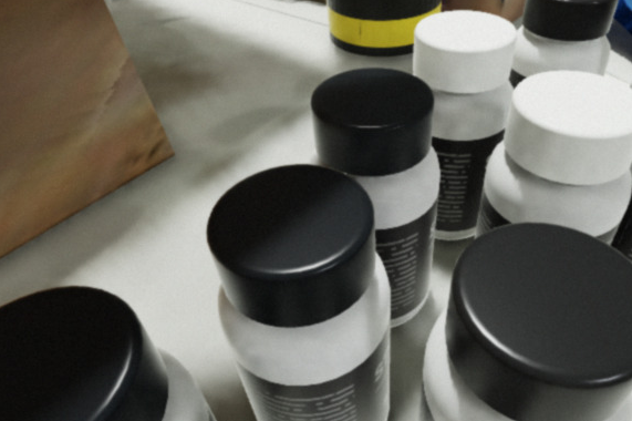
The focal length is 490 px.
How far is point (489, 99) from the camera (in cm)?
19.8
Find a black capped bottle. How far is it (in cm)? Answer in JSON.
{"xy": [293, 221], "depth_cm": 11.6}
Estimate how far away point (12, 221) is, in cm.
24.4
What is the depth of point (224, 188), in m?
0.283
